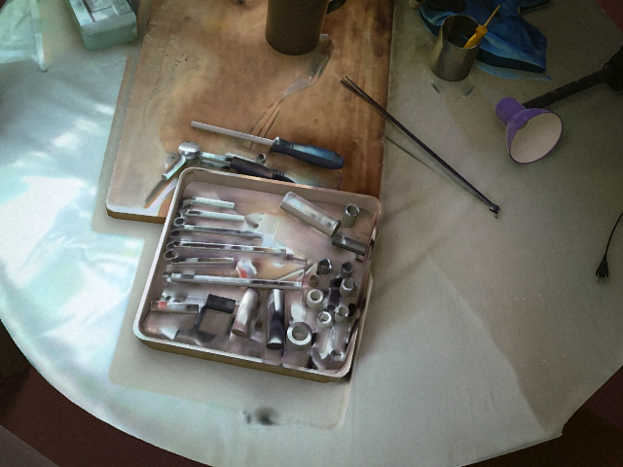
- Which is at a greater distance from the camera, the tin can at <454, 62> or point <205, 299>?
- the tin can at <454, 62>
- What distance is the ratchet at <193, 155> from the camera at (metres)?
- roughly 1.52 m
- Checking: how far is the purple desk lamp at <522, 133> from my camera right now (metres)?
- roughly 1.66 m
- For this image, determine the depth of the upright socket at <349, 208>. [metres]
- roughly 1.49 m
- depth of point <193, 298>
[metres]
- roughly 1.41 m
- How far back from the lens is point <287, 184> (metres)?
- roughly 1.50 m
